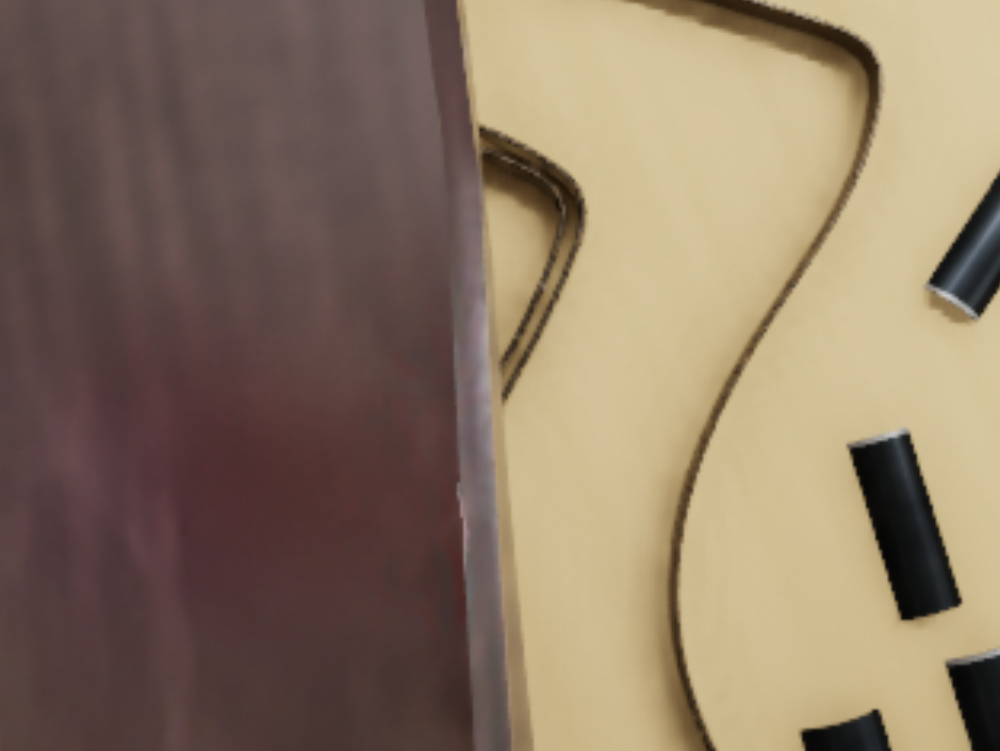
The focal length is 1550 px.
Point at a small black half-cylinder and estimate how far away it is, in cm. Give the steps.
Position in the image: (915, 570)
Opposite edges: (877, 434), (932, 614)
Size in pixels = sqrt((932 - 877)^2 + (614 - 434)^2) = 188 px
True size ≈ 2.4 cm
Depth = focal length * true size / size in pixels = 1550 * 2.4 / 188 = 19.8 cm
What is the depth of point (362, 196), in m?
0.137
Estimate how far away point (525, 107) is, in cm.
21.7
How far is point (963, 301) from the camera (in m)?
0.209
